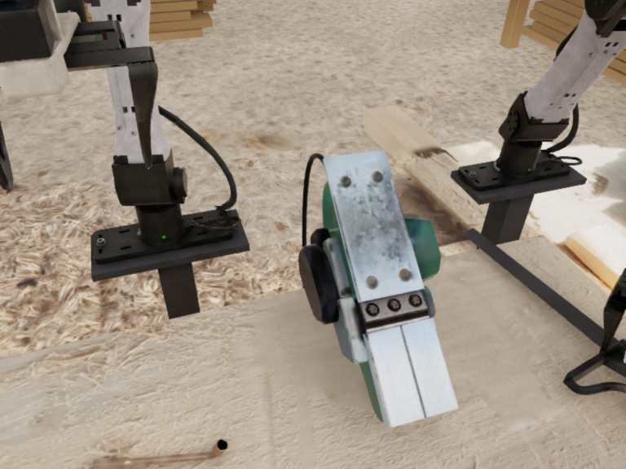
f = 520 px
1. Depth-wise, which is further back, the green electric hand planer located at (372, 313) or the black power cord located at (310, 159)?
the black power cord
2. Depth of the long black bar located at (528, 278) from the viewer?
726 millimeters
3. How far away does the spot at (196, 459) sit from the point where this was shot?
525 millimeters
